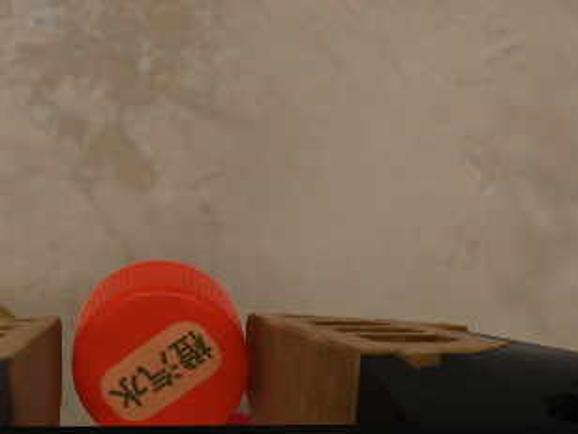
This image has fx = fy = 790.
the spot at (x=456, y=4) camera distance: 18 cm
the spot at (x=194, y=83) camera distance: 18 cm
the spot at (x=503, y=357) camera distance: 9 cm
